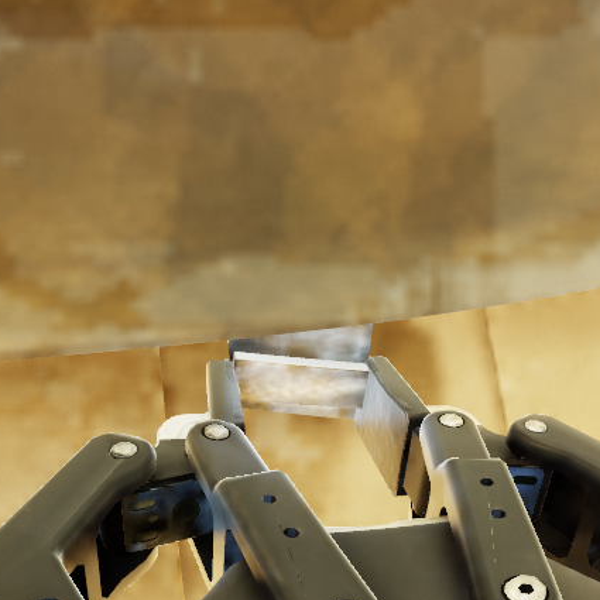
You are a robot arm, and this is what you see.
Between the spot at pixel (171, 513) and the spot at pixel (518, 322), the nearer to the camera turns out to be the spot at pixel (171, 513).
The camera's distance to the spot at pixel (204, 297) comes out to 11 cm.
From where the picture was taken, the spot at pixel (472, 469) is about 11 cm away.
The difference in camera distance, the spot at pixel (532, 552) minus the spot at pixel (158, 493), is -3 cm.
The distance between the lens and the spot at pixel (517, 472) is 13 cm.
